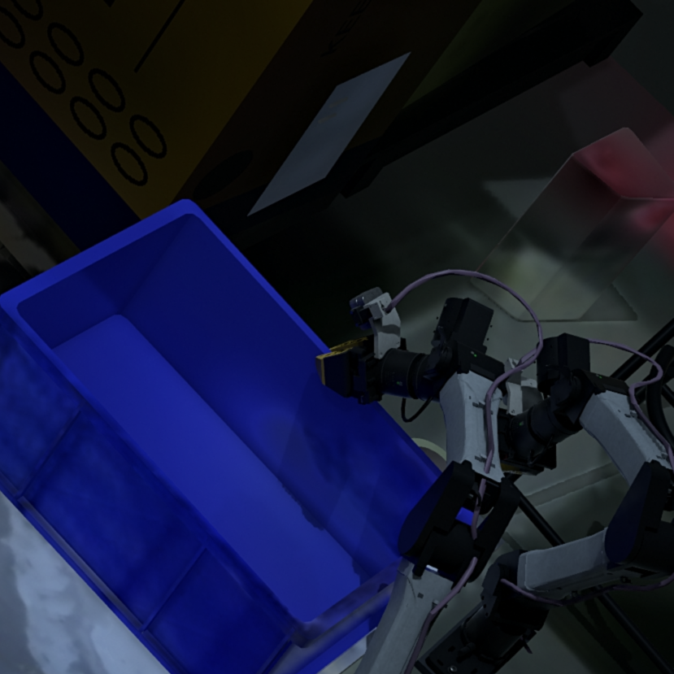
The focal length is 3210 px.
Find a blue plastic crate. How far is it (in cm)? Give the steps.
Location: (136, 364)
Endpoints: (33, 277), (364, 637)
Apparent size = √((364 − 33)² + (637 − 277)²) = 489 px
True size ≈ 62.1 cm
Distance from the camera = focal length × true size ÷ apparent size = 3210 × 62.1 ÷ 489 = 407.7 cm
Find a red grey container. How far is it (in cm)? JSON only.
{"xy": [589, 234], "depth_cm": 582.8}
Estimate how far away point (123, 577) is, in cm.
381.6
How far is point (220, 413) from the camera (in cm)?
414.0
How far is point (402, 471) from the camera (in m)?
4.002
